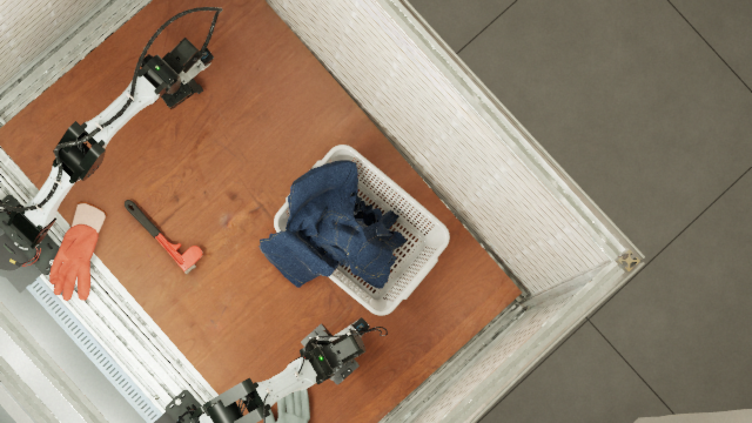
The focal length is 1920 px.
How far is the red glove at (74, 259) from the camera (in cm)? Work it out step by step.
Physical size ~ 23.6 cm
Endpoints: (65, 300), (87, 202)
Size in pixels = sqrt((87 - 65)**2 + (300 - 202)**2) = 100 px
Distance from the camera = focal length * physical size / size in pixels = 1920 * 23.6 / 100 = 453.1 cm
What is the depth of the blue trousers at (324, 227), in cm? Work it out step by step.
Physical size ~ 29.9 cm
Endpoints: (291, 186), (371, 285)
Size in pixels = sqrt((371 - 291)**2 + (285 - 186)**2) = 127 px
Distance from the camera = focal length * physical size / size in pixels = 1920 * 29.9 / 127 = 452.0 cm
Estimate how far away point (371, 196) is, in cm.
454.4
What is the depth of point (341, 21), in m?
4.136
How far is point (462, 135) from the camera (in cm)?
399.0
